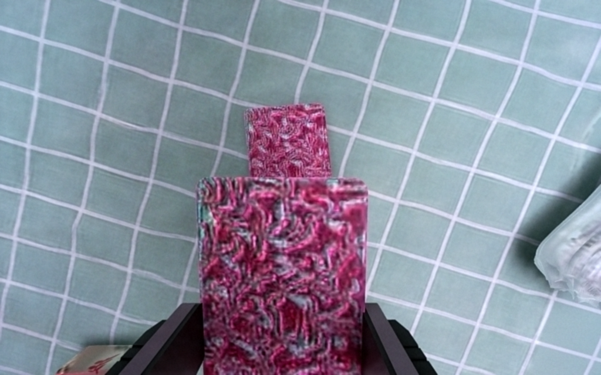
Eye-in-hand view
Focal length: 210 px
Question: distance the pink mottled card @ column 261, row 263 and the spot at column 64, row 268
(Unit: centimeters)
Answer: 21 centimeters

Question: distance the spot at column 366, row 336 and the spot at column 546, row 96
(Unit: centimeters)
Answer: 21 centimeters

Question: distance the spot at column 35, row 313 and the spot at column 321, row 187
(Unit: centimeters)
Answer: 27 centimeters

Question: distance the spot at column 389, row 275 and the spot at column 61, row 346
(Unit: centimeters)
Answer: 28 centimeters

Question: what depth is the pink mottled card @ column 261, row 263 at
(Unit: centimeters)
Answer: 7 centimeters

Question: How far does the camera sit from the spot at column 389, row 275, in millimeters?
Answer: 168 millimeters

